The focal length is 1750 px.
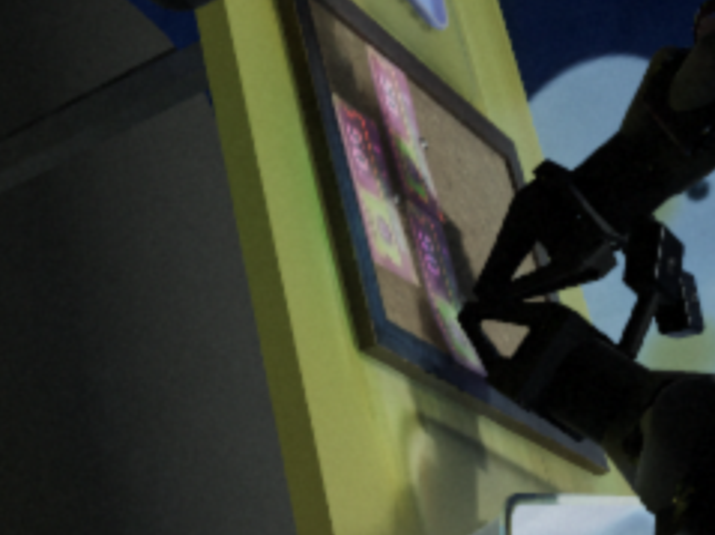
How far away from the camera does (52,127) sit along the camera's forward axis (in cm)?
181.0

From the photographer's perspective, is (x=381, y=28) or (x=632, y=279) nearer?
(x=632, y=279)

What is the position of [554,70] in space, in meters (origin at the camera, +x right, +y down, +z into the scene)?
(0.186, -0.186, 1.678)

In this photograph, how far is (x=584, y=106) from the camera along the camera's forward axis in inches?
65.46

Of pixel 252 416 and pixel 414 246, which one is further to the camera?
pixel 252 416

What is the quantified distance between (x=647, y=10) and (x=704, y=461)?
41.01 inches

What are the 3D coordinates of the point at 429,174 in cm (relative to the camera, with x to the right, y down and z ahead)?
(5.2, -6.7, 127.6)

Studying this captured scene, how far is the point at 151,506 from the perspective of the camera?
7.359ft

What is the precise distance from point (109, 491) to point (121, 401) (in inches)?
6.00

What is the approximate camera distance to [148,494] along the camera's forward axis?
2248 millimetres

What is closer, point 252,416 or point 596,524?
point 596,524

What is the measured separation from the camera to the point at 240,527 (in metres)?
2.44

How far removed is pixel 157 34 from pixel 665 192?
1.77 m

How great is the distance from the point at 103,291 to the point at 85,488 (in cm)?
33.1

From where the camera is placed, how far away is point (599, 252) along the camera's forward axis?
1173 mm

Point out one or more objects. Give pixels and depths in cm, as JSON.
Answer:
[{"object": "pink coupon", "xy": [408, 156], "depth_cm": 124.7}, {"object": "cork board", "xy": [306, 4], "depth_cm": 116.8}]

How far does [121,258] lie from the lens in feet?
7.97

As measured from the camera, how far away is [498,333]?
128.3 cm
